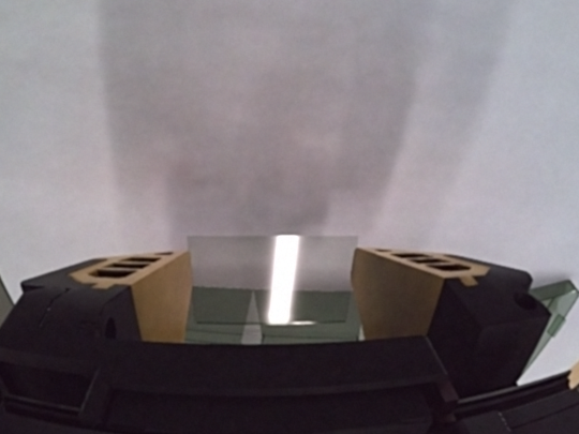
Check whether the spot at pixel (x=458, y=85) lies at a greater depth than the spot at pixel (x=202, y=369). Format: JSON
Answer:
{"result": true}
Does the spot at pixel (x=205, y=141) appear closer to the camera than the spot at pixel (x=159, y=41) in this picture? Format: JSON
Answer:
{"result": false}
How far apart, point to point, are the spot at pixel (x=499, y=139) and the spot at pixel (x=472, y=151) in cm? Format: JSON
Answer:
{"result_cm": 1.3}
